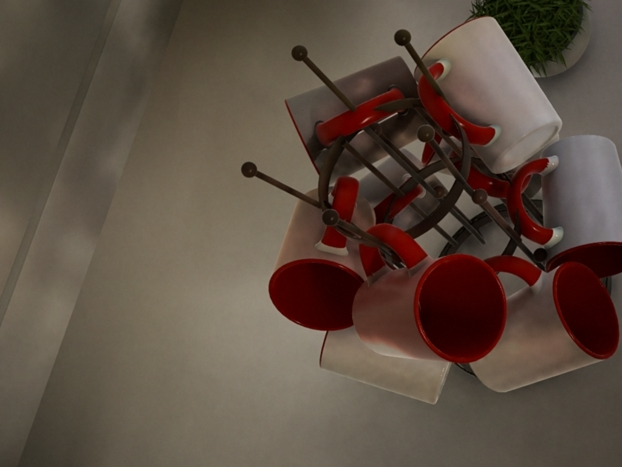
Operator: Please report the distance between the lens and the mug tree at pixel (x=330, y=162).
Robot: around 1.02 m
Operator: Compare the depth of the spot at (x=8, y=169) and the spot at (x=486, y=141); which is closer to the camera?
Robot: the spot at (x=486, y=141)
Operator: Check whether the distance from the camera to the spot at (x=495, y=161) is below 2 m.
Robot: yes
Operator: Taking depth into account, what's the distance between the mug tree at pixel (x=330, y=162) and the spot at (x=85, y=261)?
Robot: around 0.60 m
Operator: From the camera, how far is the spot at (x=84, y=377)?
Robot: around 1.48 m
